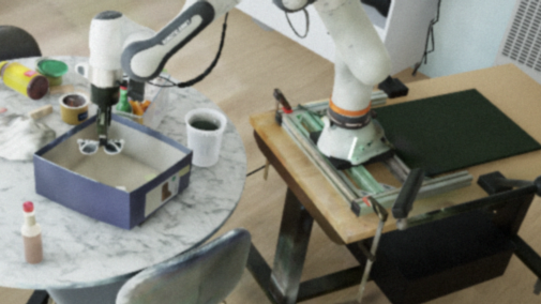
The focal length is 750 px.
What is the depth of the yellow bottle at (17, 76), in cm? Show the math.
Actual size: about 15.6 cm
Endpoints: (1, 68), (46, 92)
Apparent size = sqrt((46 - 1)^2 + (92 - 68)^2) = 51 px
Depth = focal length * actual size / apparent size = 750 * 15.6 / 51 = 229.4 cm
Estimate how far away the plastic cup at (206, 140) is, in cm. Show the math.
Actual size: about 16.7 cm
Endpoints: (206, 108), (206, 166)
Apparent size = 166 - 108 = 58 px
Depth = focal length * actual size / apparent size = 750 * 16.7 / 58 = 215.9 cm
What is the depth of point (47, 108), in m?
2.255
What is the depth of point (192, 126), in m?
2.151
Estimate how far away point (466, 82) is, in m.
2.778
